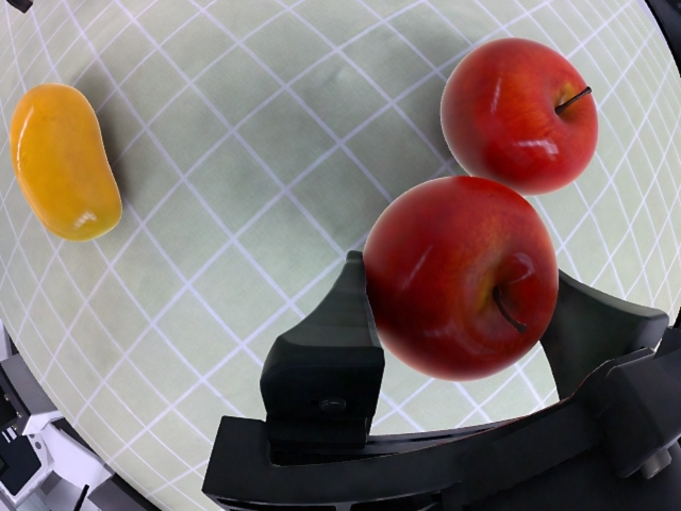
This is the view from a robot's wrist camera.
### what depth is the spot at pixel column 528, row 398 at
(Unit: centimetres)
Approximately 17.9cm.

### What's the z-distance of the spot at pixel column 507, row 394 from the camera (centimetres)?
Roughly 17.7cm.

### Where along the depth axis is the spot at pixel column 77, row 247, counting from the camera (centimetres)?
15.4cm, roughly.

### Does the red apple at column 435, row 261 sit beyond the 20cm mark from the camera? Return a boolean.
false

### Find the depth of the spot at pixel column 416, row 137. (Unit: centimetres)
15.8cm from the camera.

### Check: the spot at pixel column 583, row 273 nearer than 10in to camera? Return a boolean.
true

